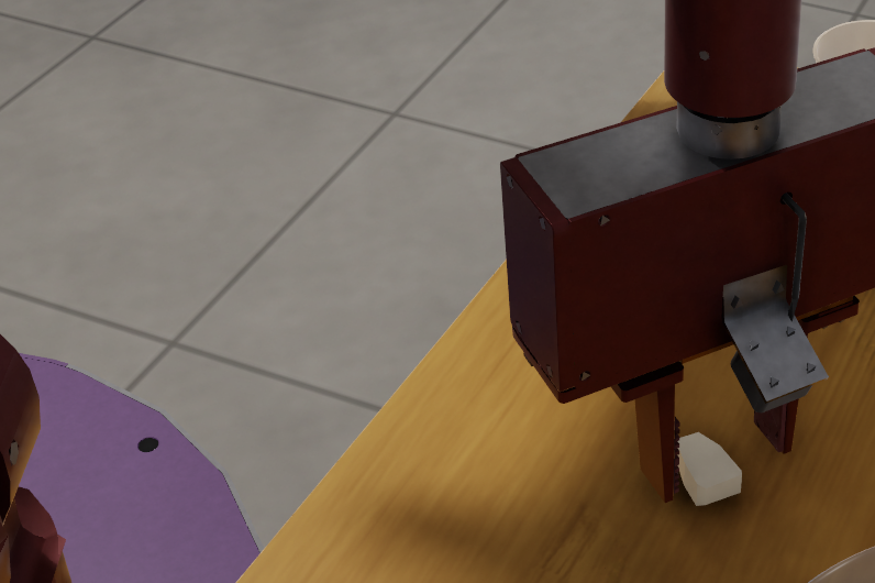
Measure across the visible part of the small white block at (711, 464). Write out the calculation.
Actual size ≈ 2.4 cm
Opposite edges: (680, 475), (730, 458)
Apparent size = √((730 − 680)² + (475 − 458)²) = 53 px
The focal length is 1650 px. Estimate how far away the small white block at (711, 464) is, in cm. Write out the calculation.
Distance = focal length × actual size ÷ apparent size = 1650 × 2.4 ÷ 53 = 74.7 cm
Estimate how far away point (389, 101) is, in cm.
181.2
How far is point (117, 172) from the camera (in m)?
1.704
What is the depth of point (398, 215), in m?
1.650
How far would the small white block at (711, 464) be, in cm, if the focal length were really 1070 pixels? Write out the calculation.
Distance = focal length × actual size ÷ apparent size = 1070 × 2.4 ÷ 53 = 48.5 cm
